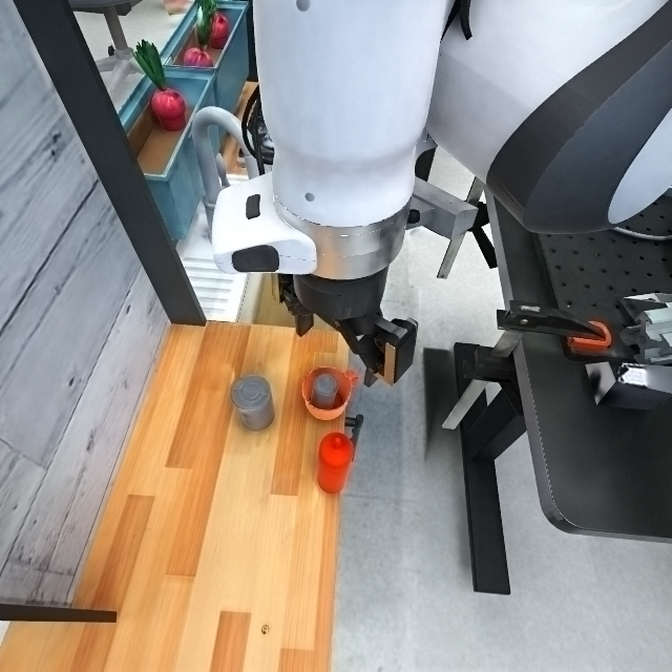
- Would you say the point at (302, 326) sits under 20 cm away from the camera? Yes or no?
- no
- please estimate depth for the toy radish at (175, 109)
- approximately 61.0 cm
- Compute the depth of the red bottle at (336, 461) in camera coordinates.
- approximately 39.6 cm
